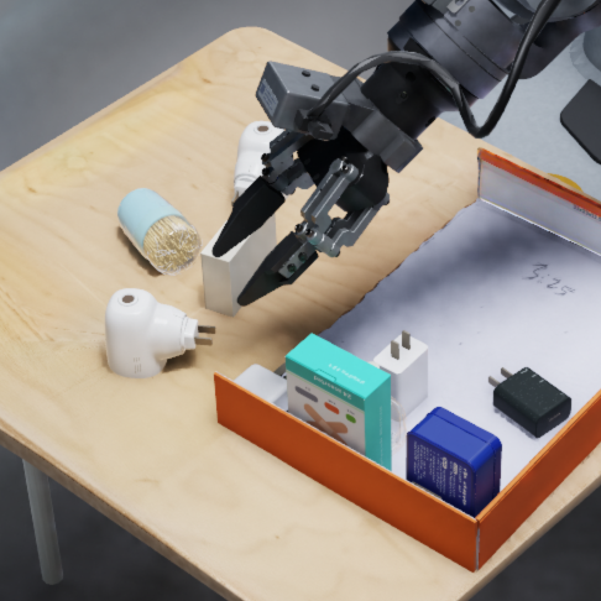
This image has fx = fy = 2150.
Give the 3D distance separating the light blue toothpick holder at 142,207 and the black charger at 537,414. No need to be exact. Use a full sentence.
The distance of the light blue toothpick holder at 142,207 from the black charger at 537,414 is about 1 ft.
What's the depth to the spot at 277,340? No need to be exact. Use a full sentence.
The camera sees the spot at 277,340 at a depth of 5 ft.
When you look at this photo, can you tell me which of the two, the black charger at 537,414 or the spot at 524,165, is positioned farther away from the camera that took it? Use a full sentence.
Of the two, the black charger at 537,414 and the spot at 524,165, the farther is the spot at 524,165.
